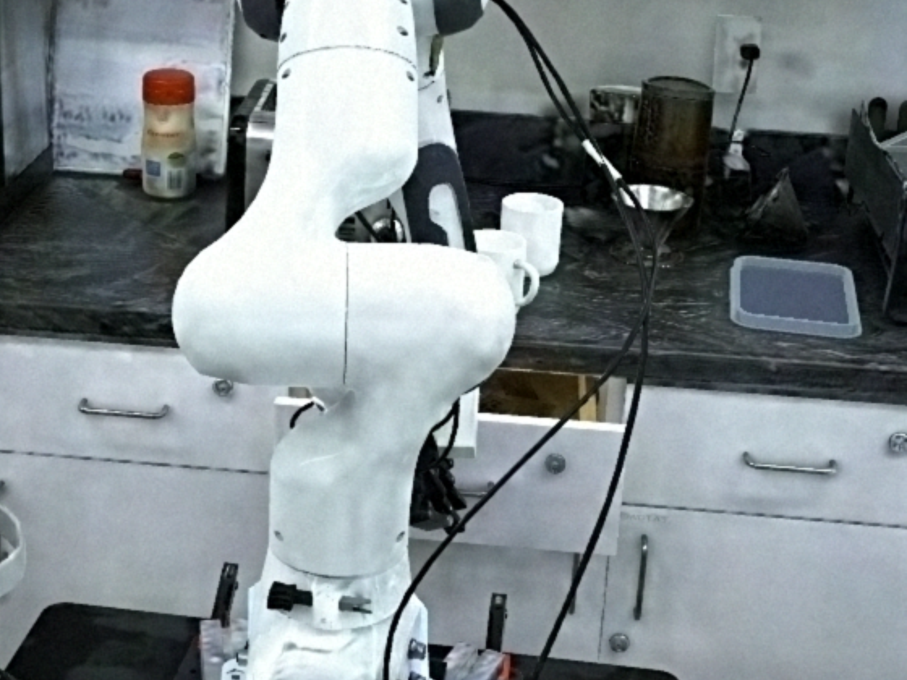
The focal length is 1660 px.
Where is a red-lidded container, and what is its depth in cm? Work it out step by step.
Location: (172, 122)
Opposite edges: (169, 68), (169, 197)
Apparent size = 197 − 68 = 129 px
Physical size ≈ 18.2 cm
Distance = focal length × physical size ÷ apparent size = 1660 × 18.2 ÷ 129 = 234.2 cm
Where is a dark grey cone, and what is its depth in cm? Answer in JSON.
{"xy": [783, 217], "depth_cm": 225.8}
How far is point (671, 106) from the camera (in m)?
2.228
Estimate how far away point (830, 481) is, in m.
1.978
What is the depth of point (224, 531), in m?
2.084
